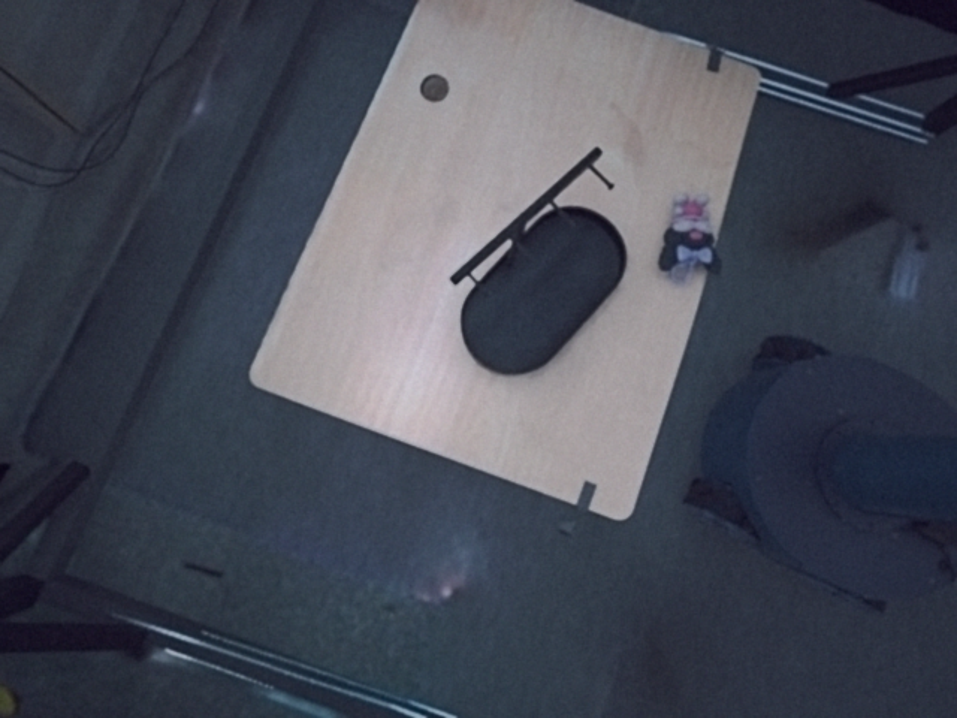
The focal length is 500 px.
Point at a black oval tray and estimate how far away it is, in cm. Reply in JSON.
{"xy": [540, 261], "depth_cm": 78.8}
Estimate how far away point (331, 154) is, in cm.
147.1
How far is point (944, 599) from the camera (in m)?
1.37
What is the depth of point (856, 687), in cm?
131.8
